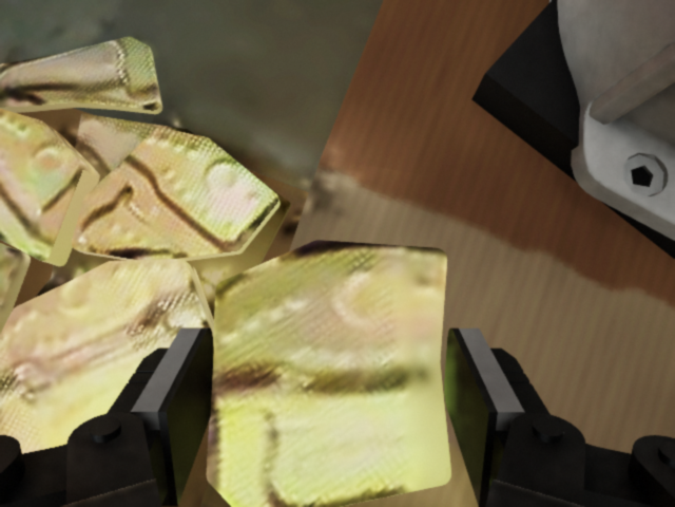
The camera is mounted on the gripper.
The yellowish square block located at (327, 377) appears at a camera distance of five inches.
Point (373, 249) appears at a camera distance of six inches.
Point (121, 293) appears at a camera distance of eight inches.
